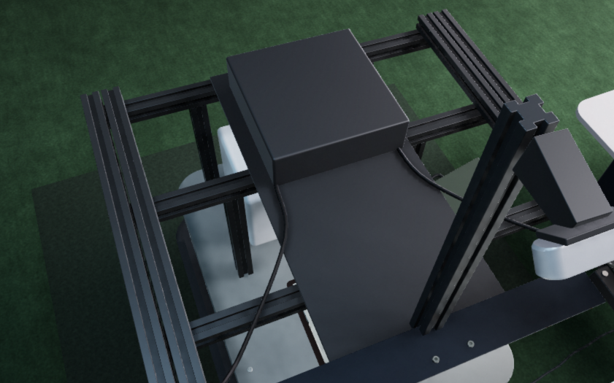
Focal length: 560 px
Need depth of the surface at x=244, y=264 from the camera. Report lengths in mm. Answer: 1111 mm.
The surface at x=604, y=347 or the surface at x=42, y=173: which one is farther away from the camera? Answer: The surface at x=42, y=173.
The surface at x=539, y=125 closer than 210 mm to the lens? Answer yes or no. Answer: No.
